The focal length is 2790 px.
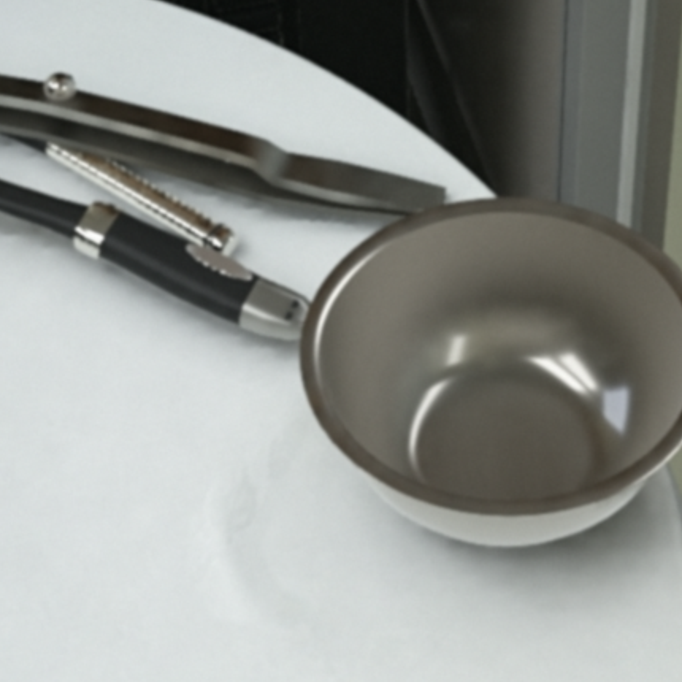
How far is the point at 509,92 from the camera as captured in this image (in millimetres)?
2174

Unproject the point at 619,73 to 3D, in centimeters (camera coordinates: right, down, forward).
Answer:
(19.2, -18.4, 193.6)

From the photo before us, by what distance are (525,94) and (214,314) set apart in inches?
32.21

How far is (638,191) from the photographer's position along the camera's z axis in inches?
80.06

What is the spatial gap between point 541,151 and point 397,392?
810 millimetres

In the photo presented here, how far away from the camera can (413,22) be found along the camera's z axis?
8.102 feet

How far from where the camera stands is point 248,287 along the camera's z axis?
1341 millimetres

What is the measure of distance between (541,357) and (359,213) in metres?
0.13

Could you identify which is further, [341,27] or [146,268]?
[341,27]

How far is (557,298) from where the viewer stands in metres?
1.33

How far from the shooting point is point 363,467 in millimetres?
1213

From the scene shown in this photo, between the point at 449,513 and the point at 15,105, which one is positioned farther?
the point at 15,105

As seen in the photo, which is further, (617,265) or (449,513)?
(617,265)

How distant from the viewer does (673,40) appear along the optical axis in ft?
6.56

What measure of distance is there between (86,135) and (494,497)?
0.30 meters

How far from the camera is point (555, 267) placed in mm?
1323

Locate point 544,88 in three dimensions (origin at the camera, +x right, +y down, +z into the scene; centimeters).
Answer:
(14.9, -18.5, 205.2)
